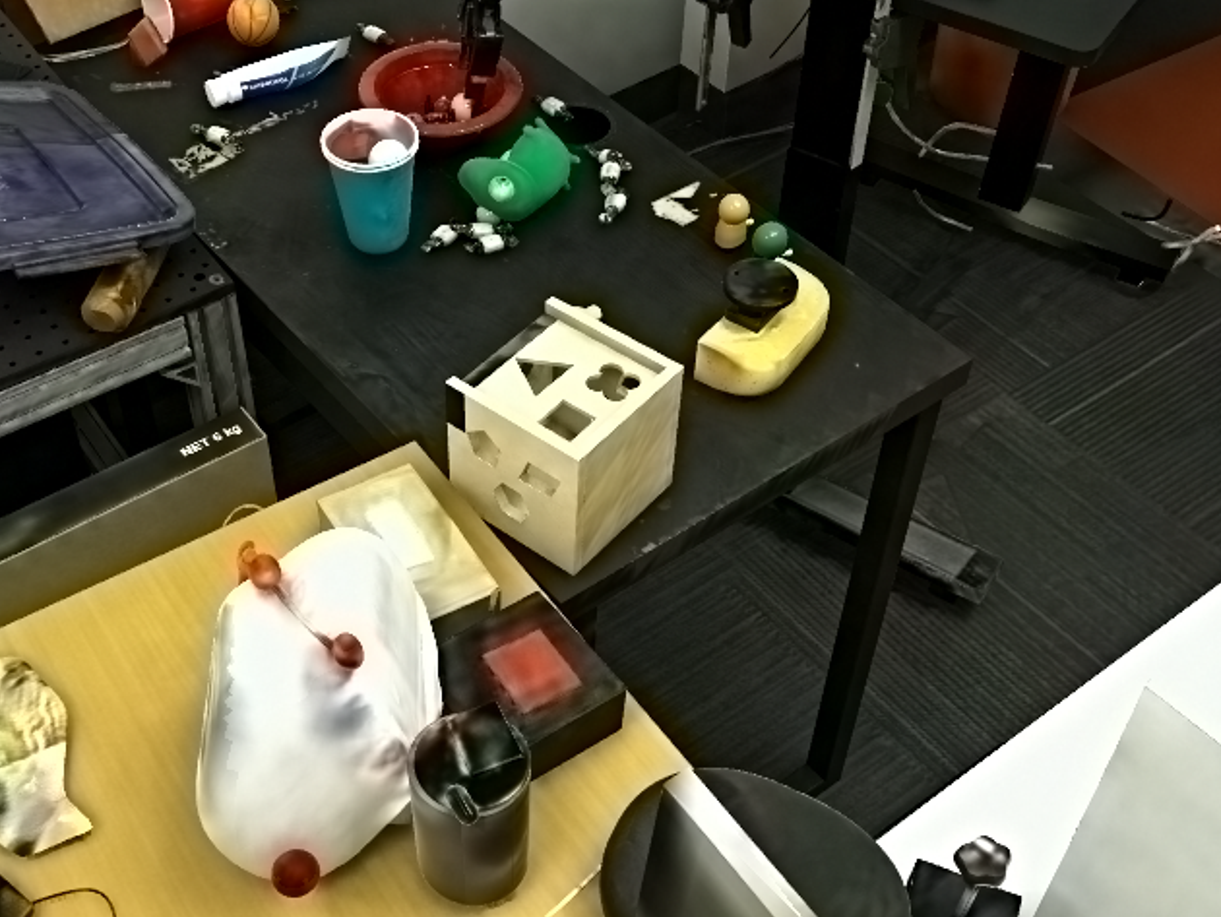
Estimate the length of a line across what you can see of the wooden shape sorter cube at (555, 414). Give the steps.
Physical span ≈ 19.0 cm
Edges: (496, 352), (645, 509)
Span in pixels = √((645 - 496)² + (509 - 352)²) = 216 px
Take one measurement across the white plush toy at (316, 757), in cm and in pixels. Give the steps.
Physical span ≈ 24.6 cm
Edges: (299, 897), (346, 527)
Span in pixels = √((346 - 299)² + (897 - 527)²) = 373 px
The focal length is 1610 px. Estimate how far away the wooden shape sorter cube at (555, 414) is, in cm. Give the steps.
Depth = focal length × physical span / span in pixels = 1610 × 19.0 / 216 = 141.6 cm
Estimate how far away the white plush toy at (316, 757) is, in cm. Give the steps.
Depth = focal length × physical span / span in pixels = 1610 × 24.6 / 373 = 106.2 cm
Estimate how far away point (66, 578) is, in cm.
153.7
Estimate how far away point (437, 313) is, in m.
1.588
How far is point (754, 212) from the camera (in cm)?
168.3
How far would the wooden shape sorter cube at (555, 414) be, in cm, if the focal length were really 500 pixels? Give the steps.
Depth = focal length × physical span / span in pixels = 500 × 19.0 / 216 = 44.0 cm
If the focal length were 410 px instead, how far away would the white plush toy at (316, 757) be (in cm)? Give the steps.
Depth = focal length × physical span / span in pixels = 410 × 24.6 / 373 = 27.0 cm
